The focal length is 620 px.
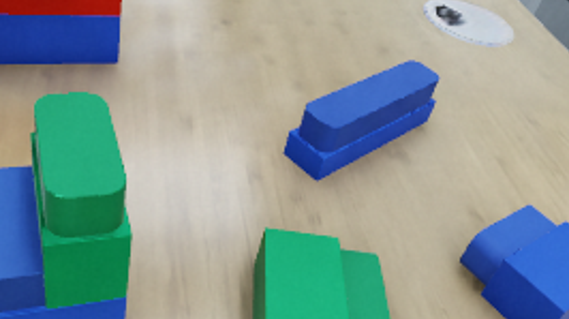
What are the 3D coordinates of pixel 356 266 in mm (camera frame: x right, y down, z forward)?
(35, 52, 301)

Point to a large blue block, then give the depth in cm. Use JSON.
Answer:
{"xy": [13, 48], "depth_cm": 40.5}

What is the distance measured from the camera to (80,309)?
0.244 metres

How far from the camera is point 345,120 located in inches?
14.82

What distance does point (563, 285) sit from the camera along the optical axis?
32.0cm

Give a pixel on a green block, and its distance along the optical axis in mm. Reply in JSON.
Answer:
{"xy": [324, 302], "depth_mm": 278}

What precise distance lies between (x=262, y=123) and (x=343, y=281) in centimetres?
16.3

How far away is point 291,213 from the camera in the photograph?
0.363 m

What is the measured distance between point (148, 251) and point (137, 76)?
161 mm

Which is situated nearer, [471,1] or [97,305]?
[97,305]

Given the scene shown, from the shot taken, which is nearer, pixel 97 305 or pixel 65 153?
pixel 65 153

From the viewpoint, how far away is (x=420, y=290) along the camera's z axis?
340mm

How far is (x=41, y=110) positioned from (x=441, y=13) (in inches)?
19.08

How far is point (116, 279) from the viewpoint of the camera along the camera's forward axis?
0.239 metres

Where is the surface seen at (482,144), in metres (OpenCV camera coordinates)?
(0.147, -0.011, 0.463)

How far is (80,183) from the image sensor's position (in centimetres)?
21.1

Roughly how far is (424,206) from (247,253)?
0.127m

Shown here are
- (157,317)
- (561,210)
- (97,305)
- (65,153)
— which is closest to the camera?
(65,153)

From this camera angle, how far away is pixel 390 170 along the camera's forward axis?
1.362 feet
